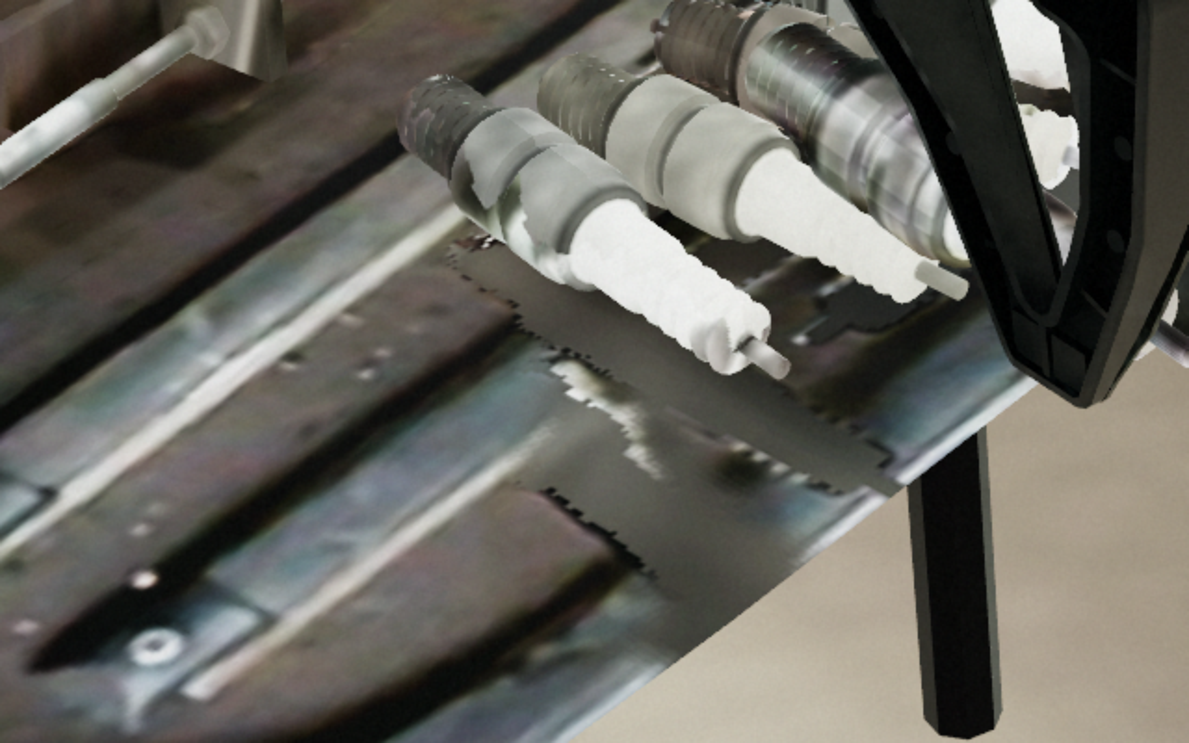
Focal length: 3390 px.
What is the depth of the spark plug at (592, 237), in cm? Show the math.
Actual size ≈ 1.7 cm
Opposite edges: (560, 283), (631, 184)
Size in the image = √((631 - 560)² + (283 - 184)²) = 122 px
Depth = focal length · actual size / size in the image = 3390 · 1.7 / 122 = 47.2 cm
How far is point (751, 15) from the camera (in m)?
0.514
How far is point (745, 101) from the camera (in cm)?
51.3
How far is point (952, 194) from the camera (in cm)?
39.0
